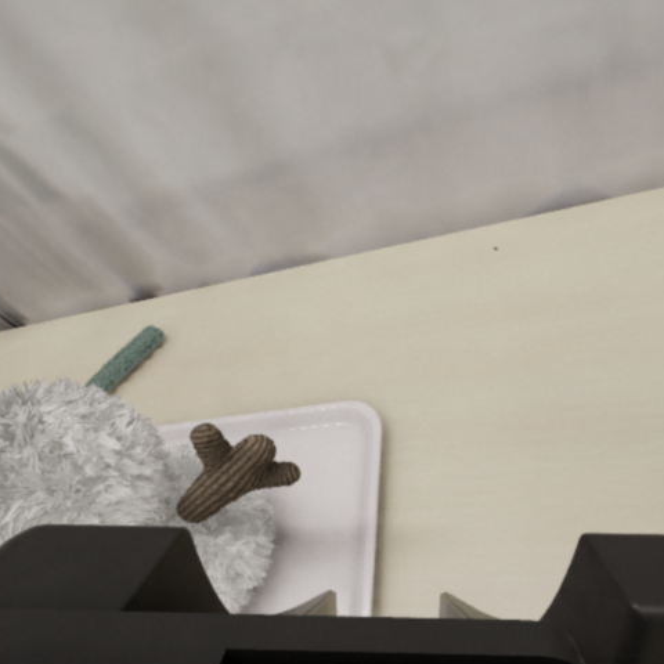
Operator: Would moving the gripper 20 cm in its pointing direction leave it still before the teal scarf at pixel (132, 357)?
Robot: yes
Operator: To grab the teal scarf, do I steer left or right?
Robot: left
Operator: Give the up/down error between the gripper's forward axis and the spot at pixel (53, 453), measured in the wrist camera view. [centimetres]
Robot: up: 4
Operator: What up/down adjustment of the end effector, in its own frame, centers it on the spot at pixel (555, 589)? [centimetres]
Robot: down: 7
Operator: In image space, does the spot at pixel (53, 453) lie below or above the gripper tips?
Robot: above
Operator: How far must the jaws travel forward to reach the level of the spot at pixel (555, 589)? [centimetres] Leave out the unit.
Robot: 6
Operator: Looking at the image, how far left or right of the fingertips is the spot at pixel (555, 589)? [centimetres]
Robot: right: 9
